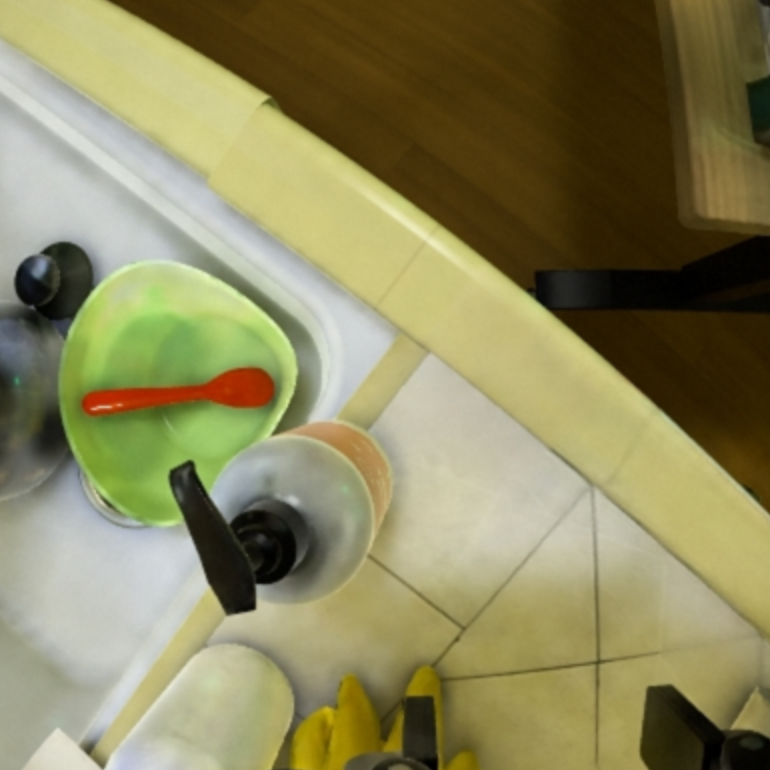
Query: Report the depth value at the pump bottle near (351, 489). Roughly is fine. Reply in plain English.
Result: 0.24 m.
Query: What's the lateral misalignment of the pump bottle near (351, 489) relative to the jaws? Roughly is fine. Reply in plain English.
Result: Approximately 0.05 m to the left.
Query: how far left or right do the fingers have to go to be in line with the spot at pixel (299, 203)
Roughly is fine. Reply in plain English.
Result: About 0.09 m to the left, I think.
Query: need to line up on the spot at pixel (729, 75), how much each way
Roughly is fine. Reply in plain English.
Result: Slide 0.18 m to the right and 0.31 m up.
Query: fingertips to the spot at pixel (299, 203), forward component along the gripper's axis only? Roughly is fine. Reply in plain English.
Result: 0.18 m ahead.
